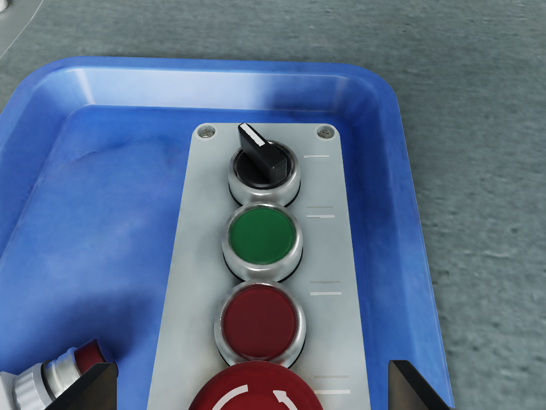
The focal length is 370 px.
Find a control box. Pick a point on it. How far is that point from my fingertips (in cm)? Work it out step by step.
Where the fingertips would meet: at (254, 371), depth ≈ 13.0 cm
Control box: at (282, 207), depth ≈ 13.4 cm
Forward = object depth - fingertip depth = 13.4 - 13.0 = 0.4 cm
Right of the fingertips ≈ 1.0 cm
Down from the fingertips ≈ -5.8 cm
Straight-line distance = sqrt(forward^2 + right^2 + down^2) = sqrt(0.4^2 + 1.0^2 + (-5.8)^2) = 5.9 cm
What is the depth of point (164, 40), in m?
0.32
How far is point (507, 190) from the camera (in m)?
0.24
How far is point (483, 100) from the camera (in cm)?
28.2
